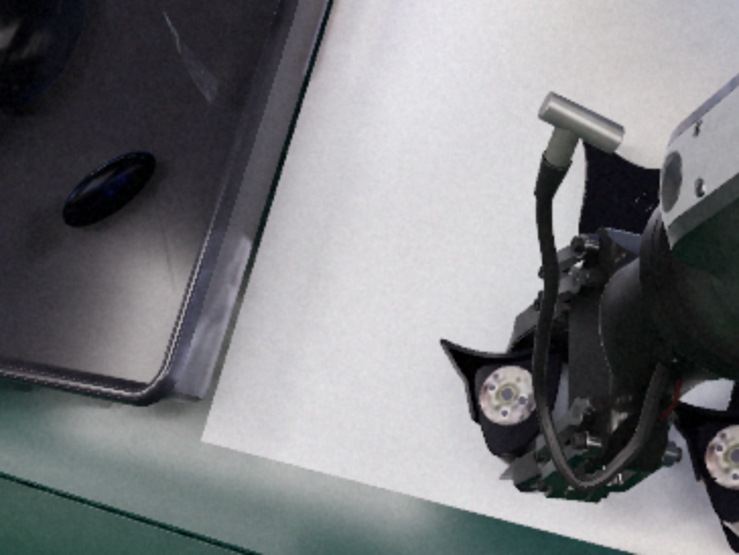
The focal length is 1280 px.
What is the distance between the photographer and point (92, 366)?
2.458 ft

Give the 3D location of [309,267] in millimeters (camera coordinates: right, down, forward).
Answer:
(-33, -5, 707)

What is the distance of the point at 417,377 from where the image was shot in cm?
65.2

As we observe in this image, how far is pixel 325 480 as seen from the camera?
65.9cm

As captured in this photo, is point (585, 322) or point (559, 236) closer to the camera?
point (585, 322)

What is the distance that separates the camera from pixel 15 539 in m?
0.76

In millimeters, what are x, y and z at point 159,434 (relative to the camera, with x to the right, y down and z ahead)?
(-117, 88, 719)

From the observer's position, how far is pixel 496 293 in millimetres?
648

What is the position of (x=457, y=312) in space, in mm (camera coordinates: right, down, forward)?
(45, 18, 654)

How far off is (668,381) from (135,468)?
378 millimetres

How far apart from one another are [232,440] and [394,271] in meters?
0.13

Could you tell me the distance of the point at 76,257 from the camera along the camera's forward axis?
786mm

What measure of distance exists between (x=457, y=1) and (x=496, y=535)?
11.94 inches

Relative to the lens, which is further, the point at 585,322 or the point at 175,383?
the point at 175,383

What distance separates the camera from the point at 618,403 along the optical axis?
446mm

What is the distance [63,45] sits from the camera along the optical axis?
0.84m

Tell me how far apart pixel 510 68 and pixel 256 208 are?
16.0cm

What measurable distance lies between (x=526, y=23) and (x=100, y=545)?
1.233 feet

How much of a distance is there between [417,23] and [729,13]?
17.9cm

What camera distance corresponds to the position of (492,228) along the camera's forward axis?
0.66 m
